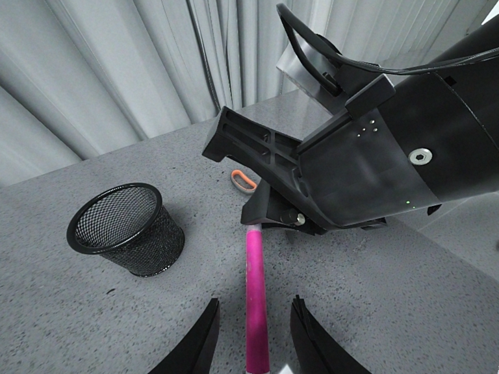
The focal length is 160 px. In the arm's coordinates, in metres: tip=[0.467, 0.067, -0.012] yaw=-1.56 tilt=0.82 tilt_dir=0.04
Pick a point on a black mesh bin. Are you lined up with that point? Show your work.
Black mesh bin: pixel (171, 239)
Spot straight below the gripper: (254, 308)
Gap right in the image ≈ -0.107 m
Gap up in the image ≈ 0.077 m
Image right, in the arm's axes = (cos(yaw), sin(yaw)) = (cos(-1.56), sin(-1.56)) = (0.011, -1.000)
Image up, in the arm's axes = (-sin(yaw), cos(yaw)) = (1.000, 0.011)
Move = gap right × image right + gap up × image up = -0.107 × (0.011, -1.000) + 0.077 × (1.000, 0.011) = (0.076, 0.108) m
Target = tip + move = (0.467, 0.067) + (0.076, 0.108) = (0.543, 0.175) m
Distance to move = √(0.076² + 0.108²) = 0.132 m
Lined up (within 0.02 m)? 0.132 ≥ 0.02, so no
